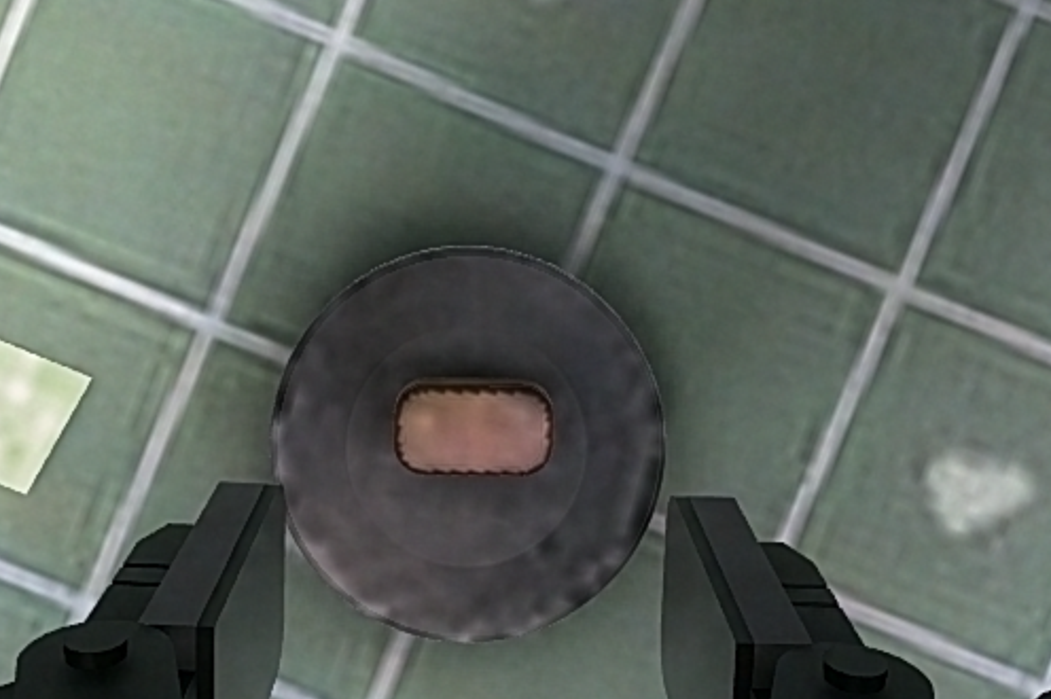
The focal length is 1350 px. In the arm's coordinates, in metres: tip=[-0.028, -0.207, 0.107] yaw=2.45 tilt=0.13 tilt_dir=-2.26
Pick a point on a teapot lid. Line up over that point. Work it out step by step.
Teapot lid: at (412, 395)
Spot straight below the gripper: (474, 476)
Gap right in the picture ≈ -0.009 m
Gap up in the picture ≈ 0.013 m
Picture right, in the arm's axes = (cos(yaw), sin(yaw)) = (cos(2.45), sin(2.45)) = (-0.770, 0.638)
Picture up, in the arm's axes = (-sin(yaw), cos(yaw)) = (-0.638, -0.770)
Move = gap right × picture right + gap up × picture up = -0.009 × (-0.770, 0.638) + 0.013 × (-0.638, -0.770) = (-0.001, -0.016) m
Goal = tip + move = (-0.028, -0.207) + (-0.001, -0.016) = (-0.029, -0.223) m
Distance to move = √((-0.001)² + (-0.016)²) = 0.016 m
Lined up before moving (within 0.02 m)? 0.016 < 0.02, so yes
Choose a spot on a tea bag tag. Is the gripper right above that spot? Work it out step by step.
Tea bag tag: at (11, 411)
Spot straight below the gripper: (474, 476)
Gap right in the picture ≈ -0.074 m
Gap up in the picture ≈ 0.005 m
Picture right, in the arm's axes = (cos(yaw), sin(yaw)) = (cos(2.45), sin(2.45)) = (-0.770, 0.638)
Picture up, in the arm's axes = (-sin(yaw), cos(yaw)) = (-0.638, -0.770)
Move = gap right × picture right + gap up × picture up = -0.074 × (-0.770, 0.638) + 0.005 × (-0.638, -0.770) = (0.054, -0.051) m
Goal = tip + move = (-0.028, -0.207) + (0.054, -0.051) = (0.026, -0.258) m
Distance to move = √(0.054² + (-0.051)²) = 0.074 m
Lined up (within 0.02 m)? 0.074 ≥ 0.02, so no
